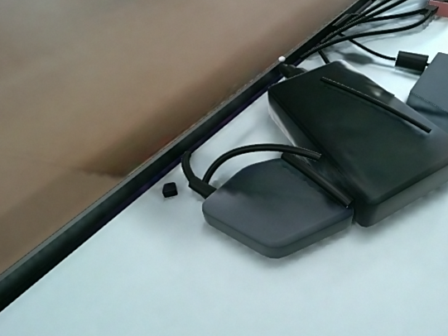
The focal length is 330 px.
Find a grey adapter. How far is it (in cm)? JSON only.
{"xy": [285, 221], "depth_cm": 22.8}
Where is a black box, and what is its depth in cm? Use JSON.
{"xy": [387, 176], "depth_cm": 23.2}
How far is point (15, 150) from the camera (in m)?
0.310
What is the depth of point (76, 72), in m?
0.398
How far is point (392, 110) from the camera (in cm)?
26.9
